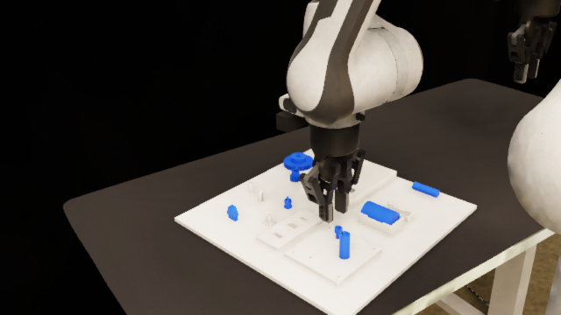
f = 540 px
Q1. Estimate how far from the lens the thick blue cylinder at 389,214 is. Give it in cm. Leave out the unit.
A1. 88.2

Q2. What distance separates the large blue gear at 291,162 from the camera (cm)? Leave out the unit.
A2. 111.3

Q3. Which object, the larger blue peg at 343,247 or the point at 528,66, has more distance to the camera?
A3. point at 528,66

